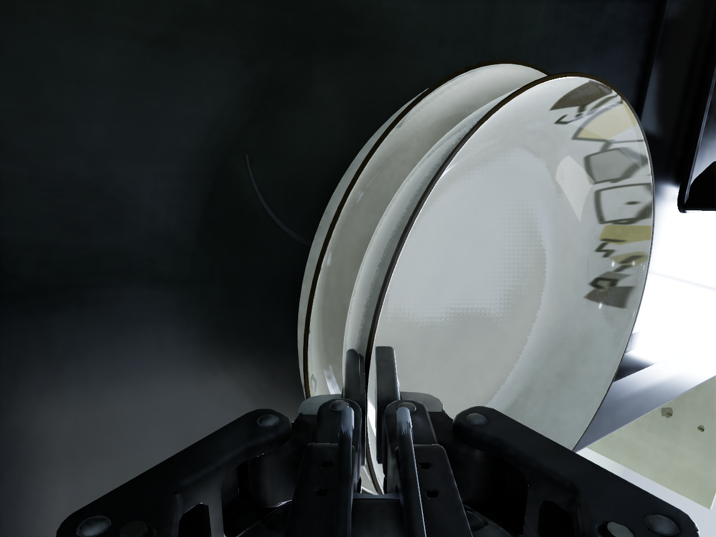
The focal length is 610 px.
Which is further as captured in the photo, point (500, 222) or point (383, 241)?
point (500, 222)

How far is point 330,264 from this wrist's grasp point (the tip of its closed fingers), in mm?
59

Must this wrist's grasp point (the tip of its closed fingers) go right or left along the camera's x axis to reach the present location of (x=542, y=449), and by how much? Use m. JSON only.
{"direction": "right", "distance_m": 0.039}

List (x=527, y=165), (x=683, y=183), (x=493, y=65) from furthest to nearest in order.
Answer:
(x=683, y=183), (x=527, y=165), (x=493, y=65)

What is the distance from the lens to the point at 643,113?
0.403 m

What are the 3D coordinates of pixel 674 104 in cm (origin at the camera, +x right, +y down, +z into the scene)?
(22.3, -11.5, 43.1)

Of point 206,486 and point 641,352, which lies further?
point 641,352

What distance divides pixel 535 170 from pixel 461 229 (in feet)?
0.172

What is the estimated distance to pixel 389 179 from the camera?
10.34 inches

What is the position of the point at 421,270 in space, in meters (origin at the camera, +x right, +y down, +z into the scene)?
(0.026, 0.001, 0.251)

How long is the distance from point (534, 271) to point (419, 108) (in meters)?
0.114

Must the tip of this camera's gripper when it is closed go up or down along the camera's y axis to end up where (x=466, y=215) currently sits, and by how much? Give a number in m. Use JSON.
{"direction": "up", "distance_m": 0.059}

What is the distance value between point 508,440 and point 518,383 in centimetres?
18.6

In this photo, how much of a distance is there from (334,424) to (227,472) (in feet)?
0.093

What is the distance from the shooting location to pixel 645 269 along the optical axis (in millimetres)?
319

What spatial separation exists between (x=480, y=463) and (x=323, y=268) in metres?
0.113

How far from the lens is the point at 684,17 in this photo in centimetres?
40.7

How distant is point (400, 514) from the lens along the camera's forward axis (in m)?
0.127

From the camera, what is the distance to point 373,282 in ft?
0.640

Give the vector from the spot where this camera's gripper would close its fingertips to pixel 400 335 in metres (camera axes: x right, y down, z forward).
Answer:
(0.014, -0.008, 0.045)

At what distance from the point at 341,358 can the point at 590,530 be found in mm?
162

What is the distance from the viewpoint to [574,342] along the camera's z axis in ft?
1.095

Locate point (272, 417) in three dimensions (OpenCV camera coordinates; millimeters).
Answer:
(-22, 38, 156)

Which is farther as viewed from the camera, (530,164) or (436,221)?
(530,164)

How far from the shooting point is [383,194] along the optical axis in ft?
0.864

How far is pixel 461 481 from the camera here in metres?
0.157

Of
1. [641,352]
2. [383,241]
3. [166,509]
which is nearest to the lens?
[166,509]
